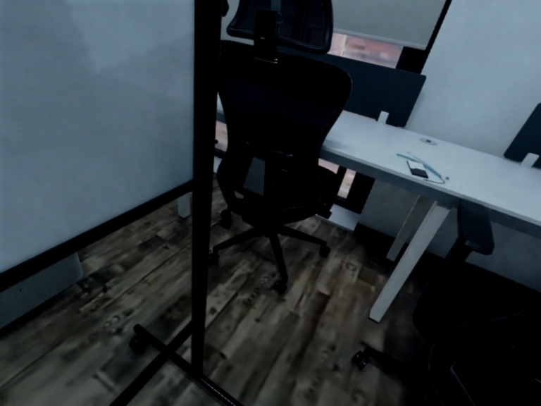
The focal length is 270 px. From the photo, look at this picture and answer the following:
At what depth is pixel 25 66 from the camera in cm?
22.4

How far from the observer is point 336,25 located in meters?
1.582

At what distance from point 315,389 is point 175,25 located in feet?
3.811

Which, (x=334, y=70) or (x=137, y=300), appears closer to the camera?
(x=334, y=70)

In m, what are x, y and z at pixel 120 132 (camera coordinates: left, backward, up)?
(0.175, -0.319, 0.082)

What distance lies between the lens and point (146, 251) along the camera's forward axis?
4.682 feet

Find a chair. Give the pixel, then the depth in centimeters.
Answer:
(289, 100), 93.8 centimeters

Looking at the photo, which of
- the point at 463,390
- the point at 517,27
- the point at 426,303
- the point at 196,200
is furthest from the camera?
the point at 517,27

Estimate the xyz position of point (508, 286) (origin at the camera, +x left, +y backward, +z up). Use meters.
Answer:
(-0.801, -0.925, -0.281)

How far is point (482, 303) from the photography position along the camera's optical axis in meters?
0.852

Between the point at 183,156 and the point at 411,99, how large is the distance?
1.285 m

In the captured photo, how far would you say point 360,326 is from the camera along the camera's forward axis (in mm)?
1266

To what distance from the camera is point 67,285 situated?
110.4 centimetres

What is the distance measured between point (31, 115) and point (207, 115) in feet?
0.746

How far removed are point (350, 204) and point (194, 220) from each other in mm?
1671

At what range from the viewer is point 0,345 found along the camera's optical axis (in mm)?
959

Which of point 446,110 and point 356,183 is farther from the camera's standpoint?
point 356,183

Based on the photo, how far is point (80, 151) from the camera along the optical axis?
0.947ft
